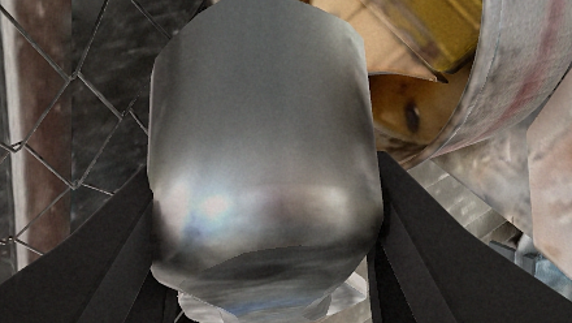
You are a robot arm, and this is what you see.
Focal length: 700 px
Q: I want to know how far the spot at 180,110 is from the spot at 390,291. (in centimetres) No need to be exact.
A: 4 centimeters
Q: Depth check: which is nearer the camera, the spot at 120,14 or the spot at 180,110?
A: the spot at 180,110
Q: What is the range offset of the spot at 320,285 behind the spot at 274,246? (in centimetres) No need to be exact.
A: 3 centimeters
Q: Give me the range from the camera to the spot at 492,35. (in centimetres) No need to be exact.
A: 25 centimeters
